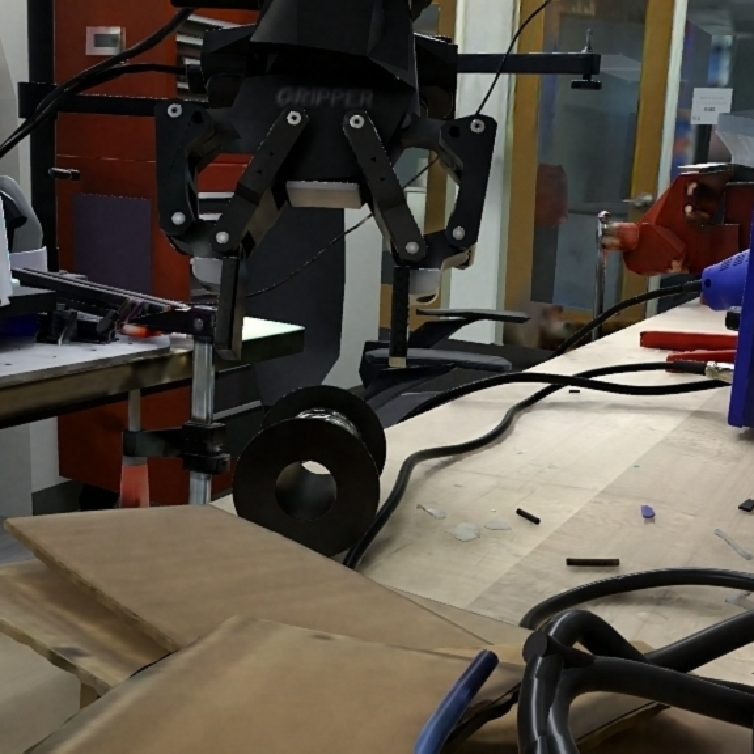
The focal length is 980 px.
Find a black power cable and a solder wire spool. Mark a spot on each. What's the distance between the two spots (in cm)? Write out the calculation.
Black power cable: at (623, 390), depth: about 62.4 cm
Solder wire spool: at (323, 423), depth: about 35.3 cm
Gap in the image plane: about 15.9 cm
Depth gap = 62.4 - 35.3 = 27.1 cm
Straight-line distance = sqrt(gap in the image plane^2 + depth gap^2) = sqrt(15.9^2 + 27.1^2) = 31.4 cm
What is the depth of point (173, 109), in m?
0.401
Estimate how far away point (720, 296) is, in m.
0.680
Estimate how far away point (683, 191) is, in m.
1.127
